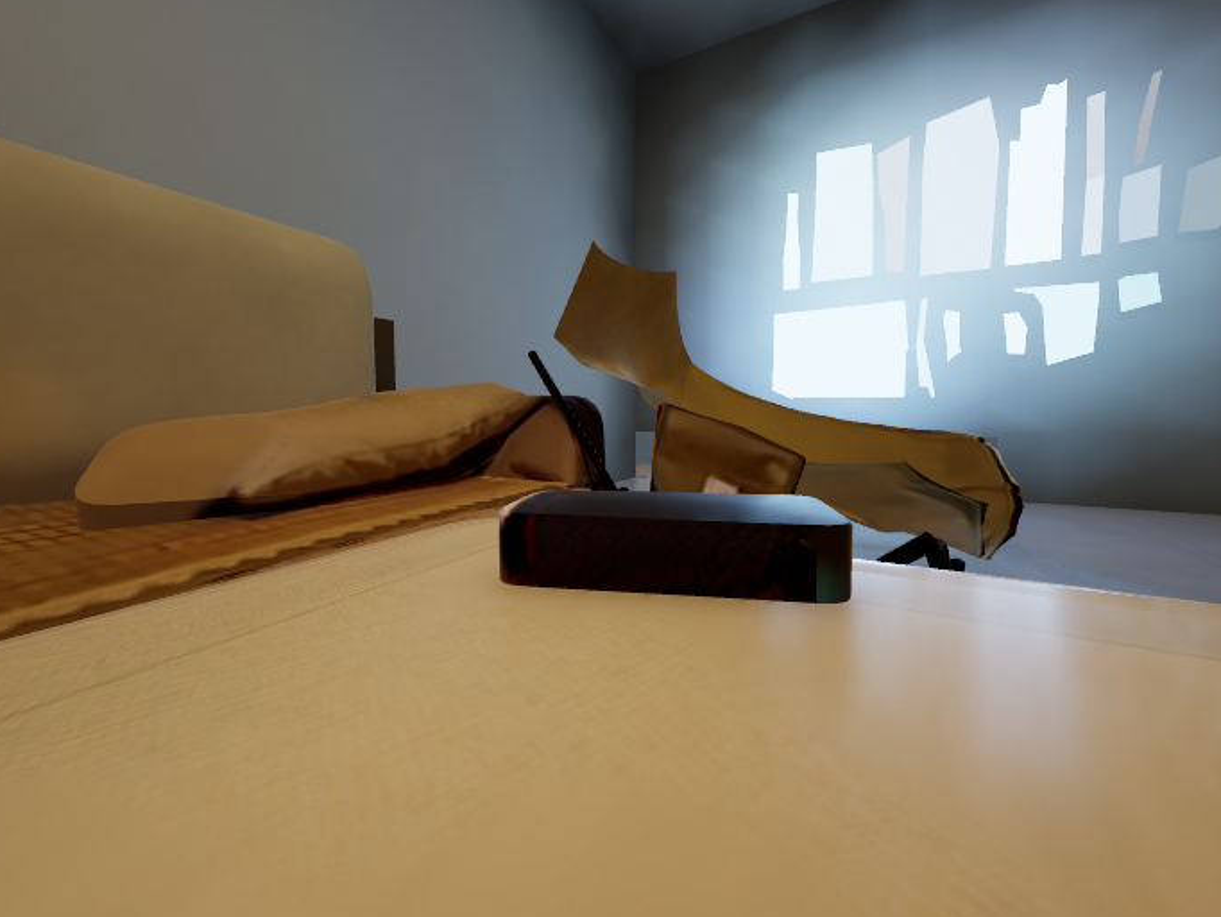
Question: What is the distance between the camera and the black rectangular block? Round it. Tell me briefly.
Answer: The black rectangular block has a depth from the camera of 0.15 metres.

